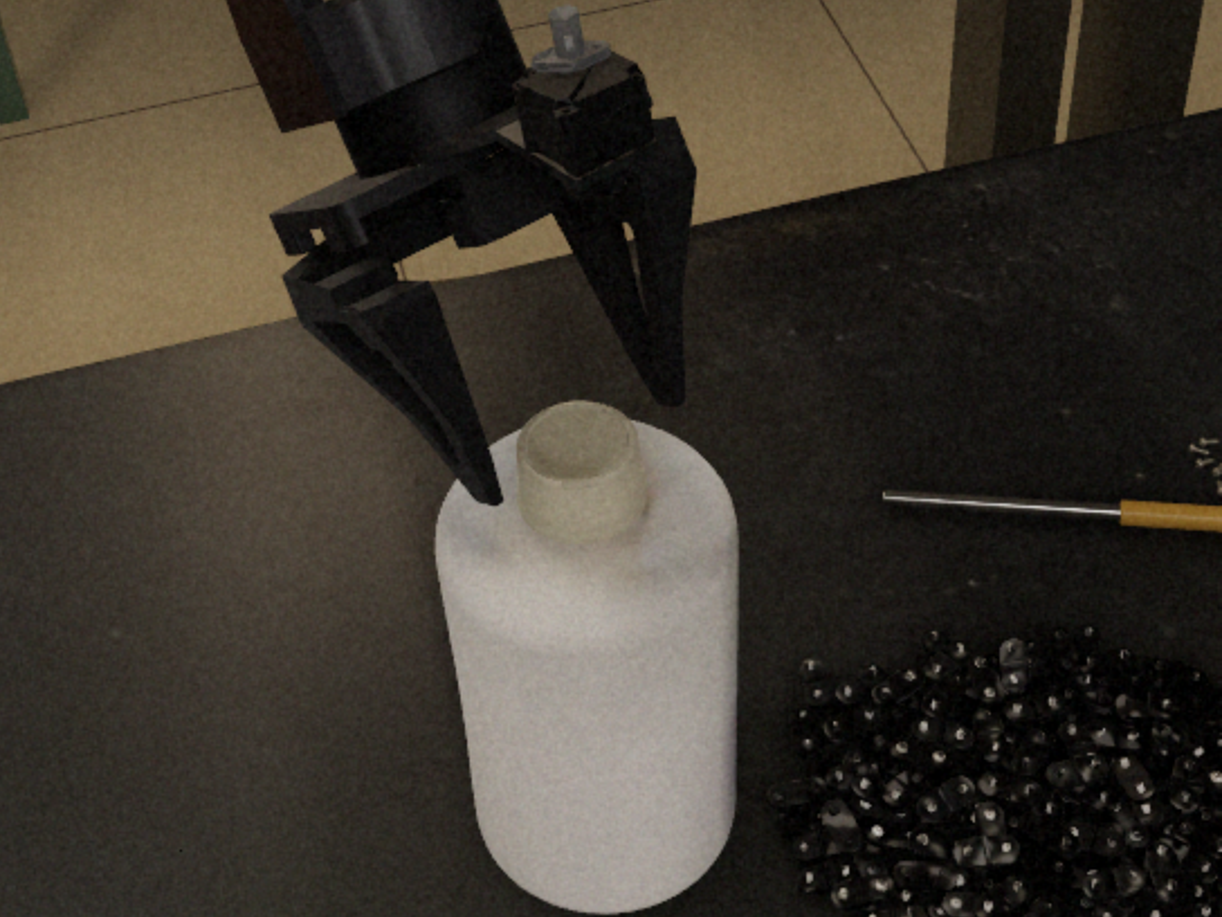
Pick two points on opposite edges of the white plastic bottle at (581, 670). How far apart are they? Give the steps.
Real size ~ 9.0 cm
Edge pixels: (458, 680), (736, 658)
Apparent size = sqrt((736 - 458)**2 + (680 - 658)**2) = 279 px
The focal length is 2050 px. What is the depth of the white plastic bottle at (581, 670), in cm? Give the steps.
Distance = focal length * real size / apparent size = 2050 * 9.0 / 279 = 66.1 cm
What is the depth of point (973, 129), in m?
1.416
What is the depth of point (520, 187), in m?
0.568
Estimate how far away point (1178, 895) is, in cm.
68.9
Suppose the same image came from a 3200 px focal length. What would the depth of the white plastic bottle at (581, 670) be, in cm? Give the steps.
Distance = focal length * real size / apparent size = 3200 * 9.0 / 279 = 103.2 cm
